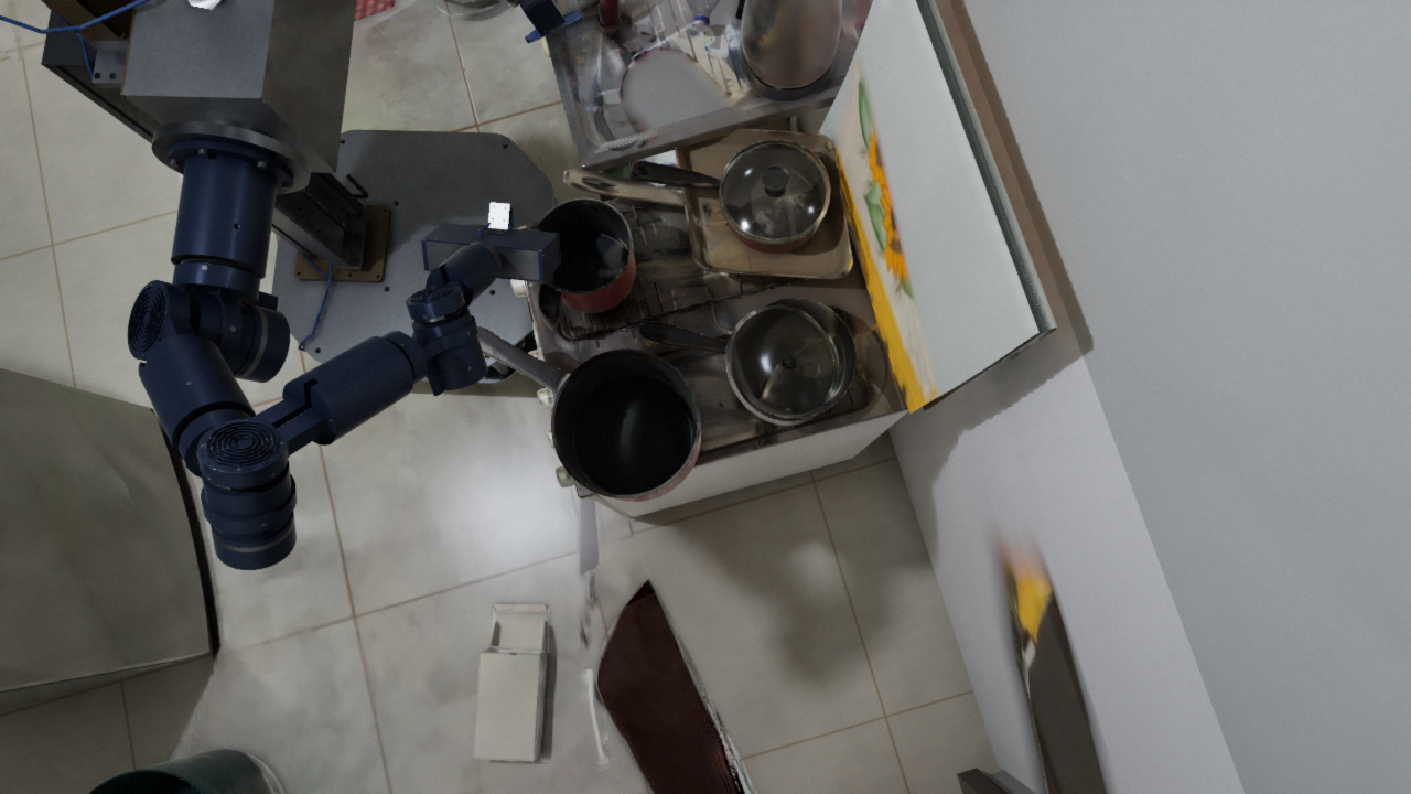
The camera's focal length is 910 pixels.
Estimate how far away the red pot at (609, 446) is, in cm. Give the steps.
True size ≈ 17.8 cm
Edge pixels: (575, 479), (593, 356)
Size in the image = √((593 - 575)² + (479 - 356)²) = 124 px
Distance from the camera = focal length · true size / size in the image = 910 · 17.8 / 124 = 130.6 cm
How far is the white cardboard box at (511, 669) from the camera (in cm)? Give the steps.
True size ≈ 34.9 cm
Edge pixels: (506, 759), (516, 604)
Size in the image = √((516 - 506)² + (759 - 604)²) = 155 px
Distance from the camera = focal length · true size / size in the image = 910 · 34.9 / 155 = 204.9 cm
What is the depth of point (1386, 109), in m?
0.57
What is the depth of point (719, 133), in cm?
148.5
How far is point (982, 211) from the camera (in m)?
1.05
